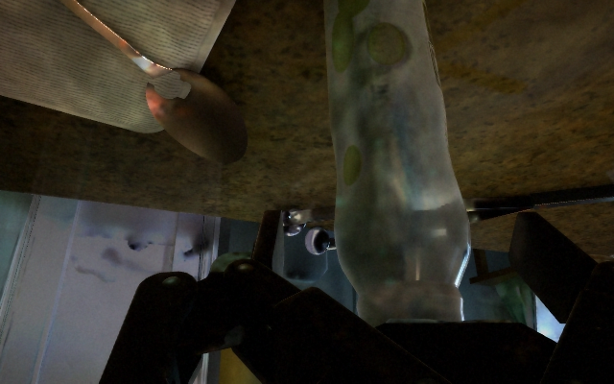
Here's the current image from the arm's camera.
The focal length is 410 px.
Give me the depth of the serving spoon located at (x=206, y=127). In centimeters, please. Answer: 32.3
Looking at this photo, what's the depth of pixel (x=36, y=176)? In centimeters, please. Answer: 42.8
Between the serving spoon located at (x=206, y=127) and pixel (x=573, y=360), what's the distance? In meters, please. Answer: 0.290
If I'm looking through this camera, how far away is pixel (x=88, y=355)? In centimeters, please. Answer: 144.1
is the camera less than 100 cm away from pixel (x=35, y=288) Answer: Nope
